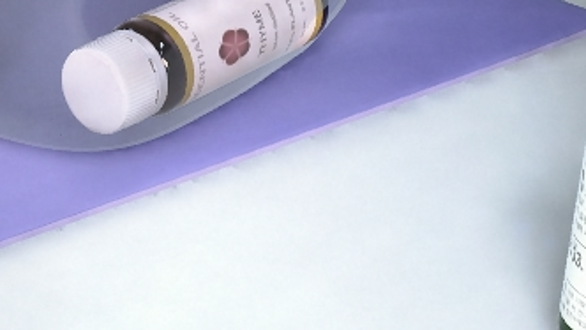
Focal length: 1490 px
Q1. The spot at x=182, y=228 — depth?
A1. 315 millimeters

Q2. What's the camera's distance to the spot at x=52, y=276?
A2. 295 millimeters

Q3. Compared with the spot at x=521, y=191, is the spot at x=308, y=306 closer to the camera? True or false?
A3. True

